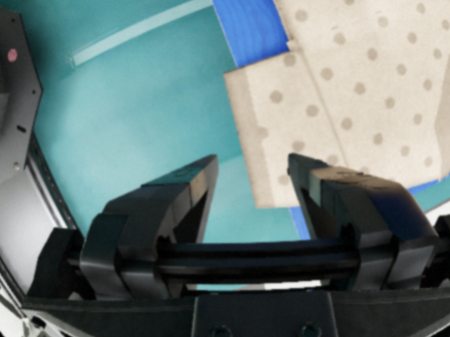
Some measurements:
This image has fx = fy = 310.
Query: Tell me the distance from the viewpoint to pixel (176, 58).
Result: 28.0cm
Query: Which way must you shift to be aligned with pixel (176, 58): left or right?
Result: Left
